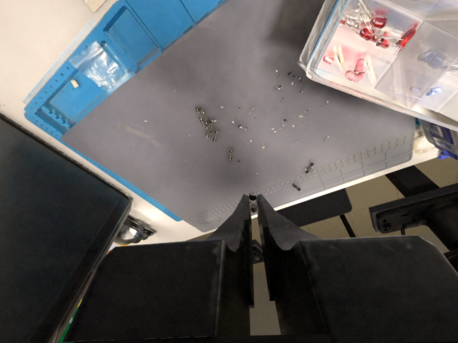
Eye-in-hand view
1. hmm, the small clear plastic bag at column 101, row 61... left of my hand or right?
Relative to the gripper, the small clear plastic bag is on the left.
2. Is the red leds at column 382, row 40 less than 30 centimetres away from the gripper tips or not?
yep
3. How much further along its pointing direction must the tool tip go to reach the level of the small clear plastic bag?
In the pointing direction, the distance still to close between the jaws and the small clear plastic bag is 12.9 centimetres.
4. I need to know whether the spot at column 96, row 248 is less than 40 centimetres from the hand's fingertips.
yep
5. Quick one: depth of the spot at column 94, row 127?
The estimated depth of the spot at column 94, row 127 from the camera is 23.7 centimetres.
6. Which way is the spot at column 94, row 127 from the fingertips, left or right, and how far?
Seen from the wrist camera, the spot at column 94, row 127 is offset from the fingertips by 19.3 centimetres left.
